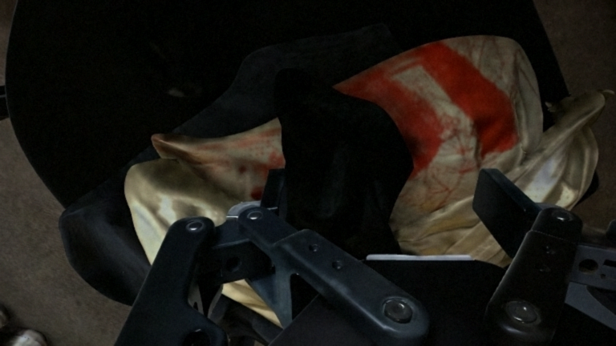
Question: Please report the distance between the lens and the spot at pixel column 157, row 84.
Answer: Close to 252 millimeters.

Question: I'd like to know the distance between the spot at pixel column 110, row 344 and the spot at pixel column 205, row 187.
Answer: 1161 millimeters or so.

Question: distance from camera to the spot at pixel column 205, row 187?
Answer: The camera is 202 millimeters from the spot at pixel column 205, row 187.

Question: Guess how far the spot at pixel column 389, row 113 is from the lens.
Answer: Close to 189 millimeters.

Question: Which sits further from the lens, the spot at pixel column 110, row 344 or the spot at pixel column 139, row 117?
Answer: The spot at pixel column 110, row 344 is farther.

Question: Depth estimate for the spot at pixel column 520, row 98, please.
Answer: Close to 192 millimeters.

